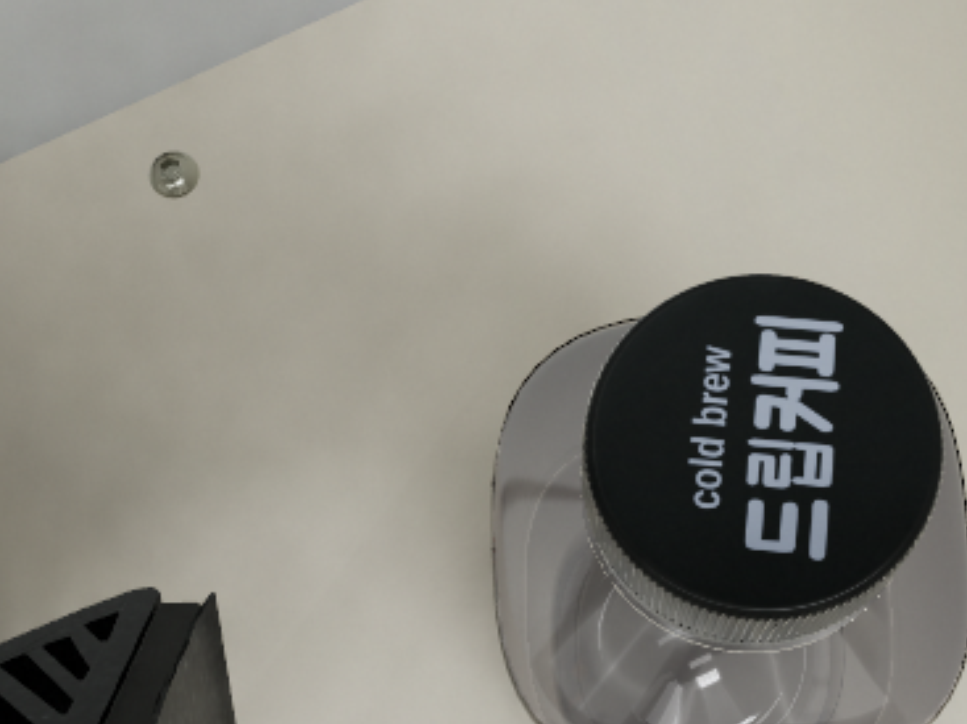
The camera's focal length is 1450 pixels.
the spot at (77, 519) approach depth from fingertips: 172 mm
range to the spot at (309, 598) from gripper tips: 199 mm
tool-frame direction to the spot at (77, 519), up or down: down
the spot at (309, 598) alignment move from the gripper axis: 72 mm left, 94 mm down
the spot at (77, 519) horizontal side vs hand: left
